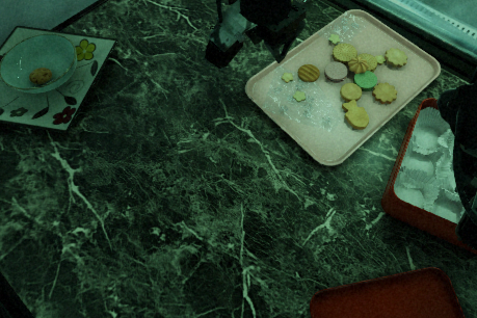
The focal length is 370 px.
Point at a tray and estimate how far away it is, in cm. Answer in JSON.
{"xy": [375, 38], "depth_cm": 71.5}
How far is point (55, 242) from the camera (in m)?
0.518
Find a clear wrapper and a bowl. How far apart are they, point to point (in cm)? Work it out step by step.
Clear wrapper: at (300, 98), depth ≈ 63.7 cm
Bowl: at (47, 55), depth ≈ 67.6 cm
Offset across the image ≈ 46.6 cm
Depth offset = 67.6 - 63.7 = 3.9 cm
Distance = √(offset across the image² + depth offset²) = √(46.6² + 3.9²) = 46.8 cm
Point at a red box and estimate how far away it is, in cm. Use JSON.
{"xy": [390, 203], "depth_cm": 51.4}
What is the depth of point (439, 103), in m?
0.363
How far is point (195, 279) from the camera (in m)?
0.494
